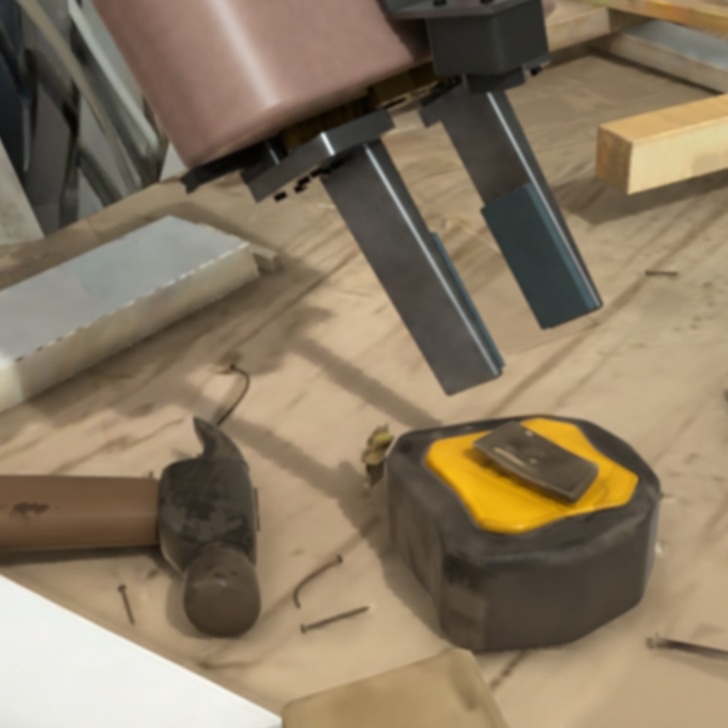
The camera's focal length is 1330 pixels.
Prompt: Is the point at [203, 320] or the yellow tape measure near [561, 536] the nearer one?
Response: the yellow tape measure near [561, 536]

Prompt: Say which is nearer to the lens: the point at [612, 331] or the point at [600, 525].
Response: the point at [600, 525]

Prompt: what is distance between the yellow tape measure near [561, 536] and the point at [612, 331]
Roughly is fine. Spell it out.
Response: nineteen centimetres

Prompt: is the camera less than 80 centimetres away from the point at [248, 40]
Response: yep

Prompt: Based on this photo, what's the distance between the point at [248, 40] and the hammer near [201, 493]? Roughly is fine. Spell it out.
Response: sixteen centimetres

